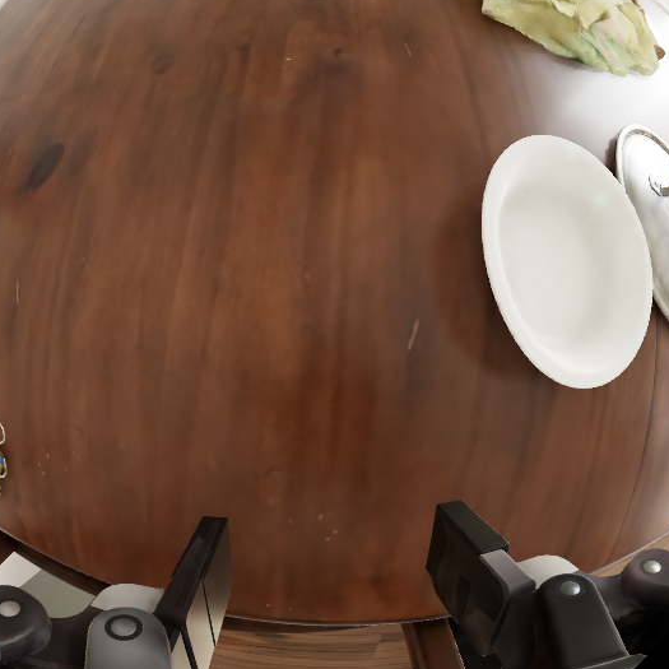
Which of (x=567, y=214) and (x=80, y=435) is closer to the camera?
(x=80, y=435)

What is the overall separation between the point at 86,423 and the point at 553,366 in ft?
0.793

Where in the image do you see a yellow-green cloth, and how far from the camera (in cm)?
[552, 19], 16.1 cm

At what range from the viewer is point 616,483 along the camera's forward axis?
17.9 cm

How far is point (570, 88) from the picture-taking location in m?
0.184

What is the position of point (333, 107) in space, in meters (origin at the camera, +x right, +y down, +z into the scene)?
(0.002, -0.129, 0.164)

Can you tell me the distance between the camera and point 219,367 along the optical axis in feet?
0.514

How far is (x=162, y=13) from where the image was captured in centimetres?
15.5

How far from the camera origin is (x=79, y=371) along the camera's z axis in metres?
0.149

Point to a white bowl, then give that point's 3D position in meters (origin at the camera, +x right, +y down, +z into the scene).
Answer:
[561, 217], at (0.145, -0.069, 0.173)

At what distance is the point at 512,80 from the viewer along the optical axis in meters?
0.178

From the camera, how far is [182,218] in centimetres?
15.6

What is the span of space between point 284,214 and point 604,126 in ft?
0.930

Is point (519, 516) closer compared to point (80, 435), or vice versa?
point (80, 435)

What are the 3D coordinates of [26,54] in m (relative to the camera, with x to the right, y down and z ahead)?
(-0.287, -0.265, 0.141)

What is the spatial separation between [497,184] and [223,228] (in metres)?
0.136

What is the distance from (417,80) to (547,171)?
9.8cm

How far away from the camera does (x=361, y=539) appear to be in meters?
0.162
